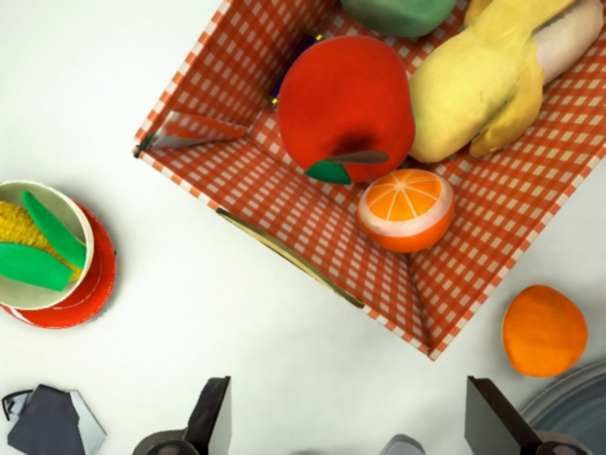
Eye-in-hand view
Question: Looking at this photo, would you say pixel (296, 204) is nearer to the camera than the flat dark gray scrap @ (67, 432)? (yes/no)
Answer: yes

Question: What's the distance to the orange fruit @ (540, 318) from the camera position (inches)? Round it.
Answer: 12 in

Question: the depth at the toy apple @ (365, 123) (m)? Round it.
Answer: 0.23 m

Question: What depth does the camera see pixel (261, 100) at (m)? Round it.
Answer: 0.30 m

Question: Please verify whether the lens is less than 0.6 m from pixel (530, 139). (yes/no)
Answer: yes

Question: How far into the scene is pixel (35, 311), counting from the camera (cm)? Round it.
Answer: 34 cm

